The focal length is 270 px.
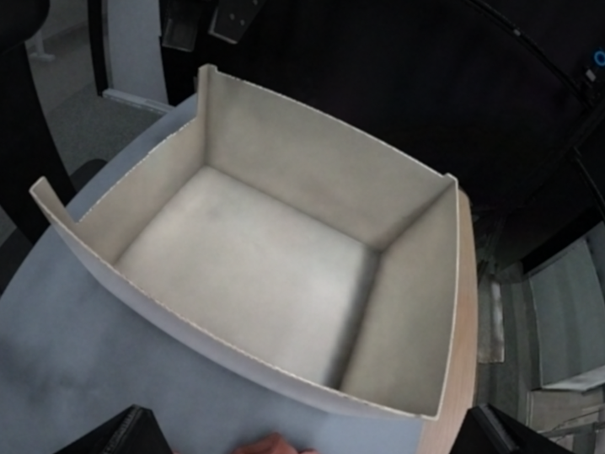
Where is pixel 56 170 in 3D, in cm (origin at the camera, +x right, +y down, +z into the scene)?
(-48.1, -11.0, 37.1)

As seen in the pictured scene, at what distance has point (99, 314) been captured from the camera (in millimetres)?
212

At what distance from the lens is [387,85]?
1030 millimetres

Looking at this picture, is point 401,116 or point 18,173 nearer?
point 18,173

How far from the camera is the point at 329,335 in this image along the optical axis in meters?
0.266

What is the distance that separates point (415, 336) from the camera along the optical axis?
0.168 m

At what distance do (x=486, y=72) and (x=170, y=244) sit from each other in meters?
1.228

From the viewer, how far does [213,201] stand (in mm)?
322

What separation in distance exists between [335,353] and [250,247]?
0.147m

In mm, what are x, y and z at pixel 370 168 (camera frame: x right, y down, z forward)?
(66, -58, 258)

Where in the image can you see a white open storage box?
(279, 184)

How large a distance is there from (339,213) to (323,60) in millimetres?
987

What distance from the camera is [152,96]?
1.299m

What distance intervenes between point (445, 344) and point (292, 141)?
0.228 meters

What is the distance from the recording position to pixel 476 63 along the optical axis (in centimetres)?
77.9

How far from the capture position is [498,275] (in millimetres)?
1323

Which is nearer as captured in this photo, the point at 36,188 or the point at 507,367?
the point at 36,188

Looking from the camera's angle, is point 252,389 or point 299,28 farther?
point 299,28
